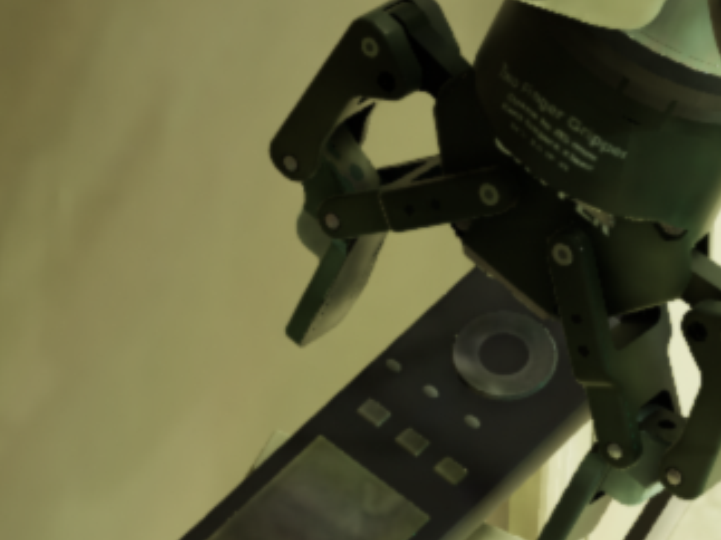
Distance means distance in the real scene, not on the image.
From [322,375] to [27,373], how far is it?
0.278 meters

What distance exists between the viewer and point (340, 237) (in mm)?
1533

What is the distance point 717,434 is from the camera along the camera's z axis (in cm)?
148.3

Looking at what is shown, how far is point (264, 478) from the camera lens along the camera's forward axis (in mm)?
1552

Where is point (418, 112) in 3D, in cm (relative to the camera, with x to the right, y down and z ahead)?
(1.9, -5.1, 187.0)

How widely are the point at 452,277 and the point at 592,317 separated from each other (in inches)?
19.86

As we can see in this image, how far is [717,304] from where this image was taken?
1475 mm

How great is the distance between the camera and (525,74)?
1451mm

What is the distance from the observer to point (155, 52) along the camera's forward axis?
1.615 metres

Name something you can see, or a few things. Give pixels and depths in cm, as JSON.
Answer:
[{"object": "long black remote control", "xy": [342, 518], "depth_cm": 154.5}]

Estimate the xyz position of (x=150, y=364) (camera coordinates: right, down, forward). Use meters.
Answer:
(-0.063, 0.029, 1.732)

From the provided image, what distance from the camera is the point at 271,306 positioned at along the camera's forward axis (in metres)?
1.817

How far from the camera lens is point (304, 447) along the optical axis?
5.110ft
